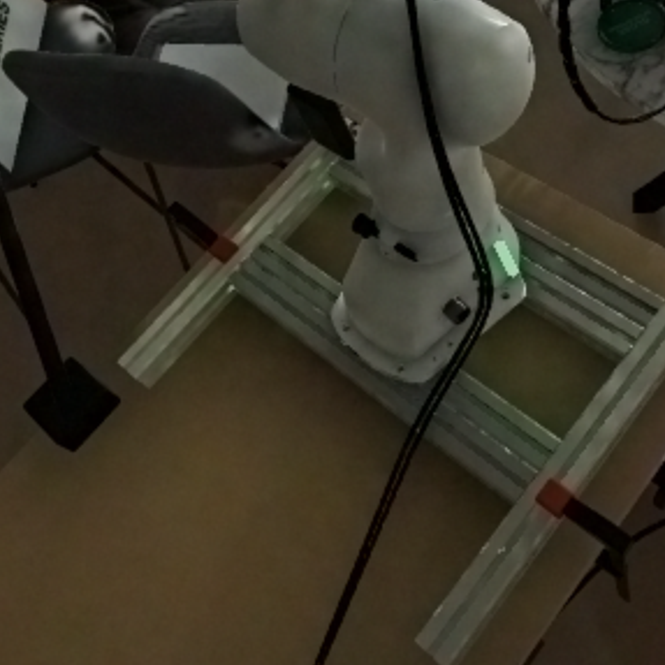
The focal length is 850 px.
Question: Depth ordering question: the spot at pixel (191, 49) in front of the chair at (114, 110) relative to the camera? Answer yes or no.
Answer: No

Question: Estimate how far from the lens the green lid at (638, 35) is. Tell me briefly.
Answer: 99.8 centimetres or so.

Question: So is the spot at pixel (547, 288) further from the camera than 200 centimetres, would you say? Answer yes or no.
Answer: No

Question: Find the distance between the spot at pixel (513, 290) and the camera. Tell me briefly.
Answer: That's 88.1 centimetres.

Question: depth of the spot at pixel (367, 499)
Tell me briefly.
Answer: 91.1 centimetres.

Question: In three-dimensional space, how far apart are the green lid at (638, 35) and the chair at (114, 110)? Tell me briefly.
Answer: Approximately 77.3 centimetres.

Question: I want the one farther from the camera, the spot at pixel (177, 149) or the spot at pixel (126, 31). Tell me briefly.
Answer: I'd go with the spot at pixel (126, 31).

Question: Depth of the spot at pixel (446, 167) from the viewer? Tell me briefly.
Answer: Approximately 59.6 centimetres.

